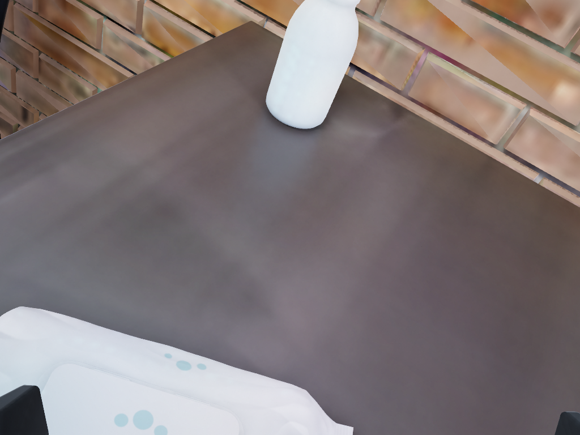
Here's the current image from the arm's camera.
The distance of the white vase @ <307, 37> from point <124, 191> is about 20 cm.
Seen from the camera, point <329, 146> lies at a depth of 53 cm.
The camera sees point <124, 191> at a depth of 41 cm.
The camera sees the white vase @ <307, 37> at a depth of 47 cm.
Depth comparison of point <351, 119> and point <211, 257>: the farther is point <351, 119>.
The depth at point <56, 278> is 34 cm.
Point <57, 161> lies at roughly 41 cm from the camera.
The depth of point <264, 7> is 66 cm.
